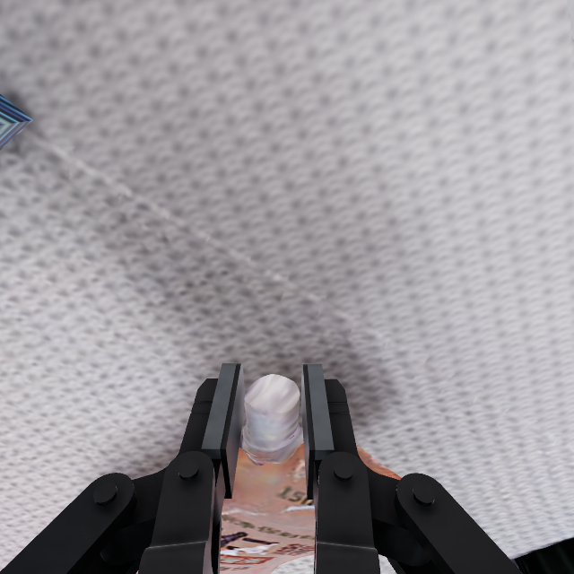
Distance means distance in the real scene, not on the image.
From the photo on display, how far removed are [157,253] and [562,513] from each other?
12.32 inches

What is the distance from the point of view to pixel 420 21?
0.13 m

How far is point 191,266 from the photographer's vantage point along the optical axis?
0.560ft

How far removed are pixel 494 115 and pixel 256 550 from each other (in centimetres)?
20.6

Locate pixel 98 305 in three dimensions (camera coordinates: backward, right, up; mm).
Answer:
(-180, -89, -9)

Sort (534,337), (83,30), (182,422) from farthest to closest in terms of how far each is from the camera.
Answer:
1. (182,422)
2. (534,337)
3. (83,30)

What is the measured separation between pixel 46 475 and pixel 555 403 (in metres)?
0.30

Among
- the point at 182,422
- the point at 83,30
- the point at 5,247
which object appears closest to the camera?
the point at 83,30

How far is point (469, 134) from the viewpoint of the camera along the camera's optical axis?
14.5 cm

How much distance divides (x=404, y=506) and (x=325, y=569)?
25 mm

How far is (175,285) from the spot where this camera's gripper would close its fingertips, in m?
0.07

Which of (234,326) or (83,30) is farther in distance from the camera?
(234,326)

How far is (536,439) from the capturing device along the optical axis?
0.743ft

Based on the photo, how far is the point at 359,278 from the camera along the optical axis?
174 millimetres

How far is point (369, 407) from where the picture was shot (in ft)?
0.70

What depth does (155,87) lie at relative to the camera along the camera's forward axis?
0.14 meters

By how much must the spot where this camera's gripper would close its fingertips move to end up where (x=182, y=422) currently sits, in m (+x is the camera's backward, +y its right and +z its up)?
(-0.084, -0.054, -0.039)

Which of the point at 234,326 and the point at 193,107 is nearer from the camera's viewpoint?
the point at 193,107

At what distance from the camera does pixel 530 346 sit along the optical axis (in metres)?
0.19

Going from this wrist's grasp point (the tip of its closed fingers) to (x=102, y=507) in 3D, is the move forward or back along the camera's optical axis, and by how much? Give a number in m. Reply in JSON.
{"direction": "back", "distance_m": 0.046}

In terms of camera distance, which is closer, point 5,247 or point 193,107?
point 193,107

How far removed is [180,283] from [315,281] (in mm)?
61

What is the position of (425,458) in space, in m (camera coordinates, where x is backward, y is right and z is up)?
(-0.234, 0.085, -0.105)

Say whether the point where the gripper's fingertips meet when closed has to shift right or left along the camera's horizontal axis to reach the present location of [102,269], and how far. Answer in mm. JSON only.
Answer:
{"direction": "left", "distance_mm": 77}

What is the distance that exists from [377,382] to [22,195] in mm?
185

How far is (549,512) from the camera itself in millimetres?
261

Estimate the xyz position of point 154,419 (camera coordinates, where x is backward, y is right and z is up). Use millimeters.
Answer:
(-215, -74, -74)
